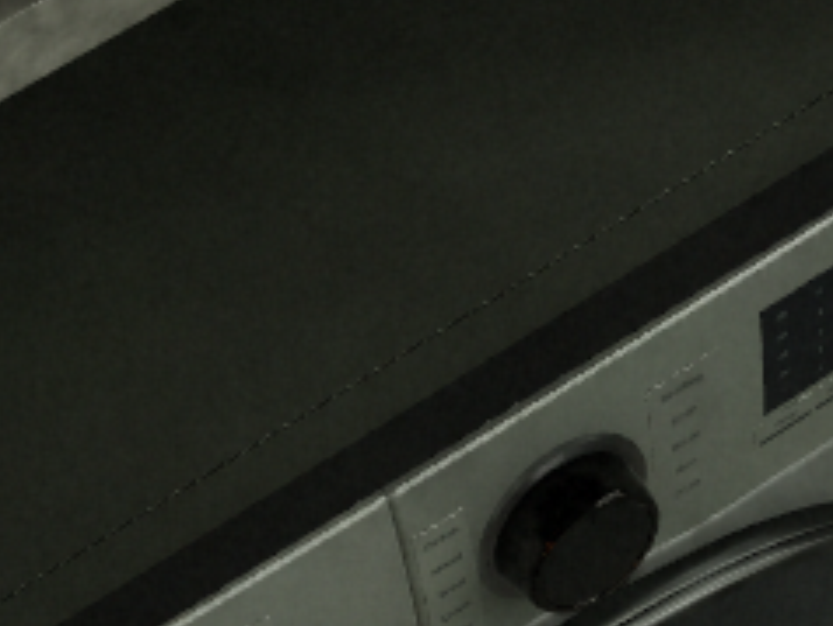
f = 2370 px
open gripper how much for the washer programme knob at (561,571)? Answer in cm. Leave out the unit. 6.3
